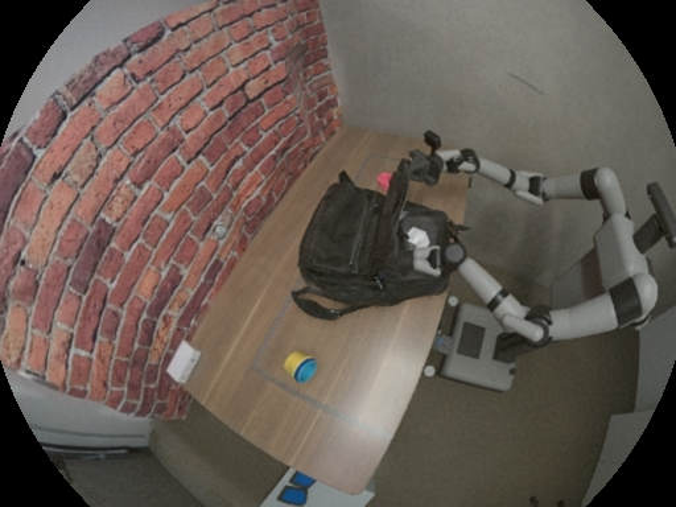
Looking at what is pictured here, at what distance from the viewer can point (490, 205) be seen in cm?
124.5

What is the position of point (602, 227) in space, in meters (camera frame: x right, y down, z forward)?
(0.707, -0.069, 0.371)

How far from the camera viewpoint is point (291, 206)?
3.238 feet

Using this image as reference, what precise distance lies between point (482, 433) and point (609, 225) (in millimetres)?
1424

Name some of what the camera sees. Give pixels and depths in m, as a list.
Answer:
- black backpack (366, 233): 0.699 m
- white power outlet box (178, 363): 0.640 m
- yellow round container (295, 362): 0.597 m

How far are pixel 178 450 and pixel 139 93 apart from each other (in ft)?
7.082

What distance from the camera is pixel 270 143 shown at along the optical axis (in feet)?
2.663

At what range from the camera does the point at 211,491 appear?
0.967 m

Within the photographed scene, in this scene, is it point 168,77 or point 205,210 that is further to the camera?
point 205,210

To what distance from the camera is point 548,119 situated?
681 millimetres

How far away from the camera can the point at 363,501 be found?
764mm

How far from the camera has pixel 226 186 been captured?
0.717 m

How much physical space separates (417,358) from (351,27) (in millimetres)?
1349

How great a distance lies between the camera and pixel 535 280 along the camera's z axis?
149.0cm

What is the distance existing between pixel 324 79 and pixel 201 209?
87.5 cm

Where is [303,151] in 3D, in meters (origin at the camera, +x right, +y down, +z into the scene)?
(-0.152, -0.445, 0.991)

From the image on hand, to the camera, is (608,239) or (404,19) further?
(404,19)

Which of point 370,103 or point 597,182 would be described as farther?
point 370,103
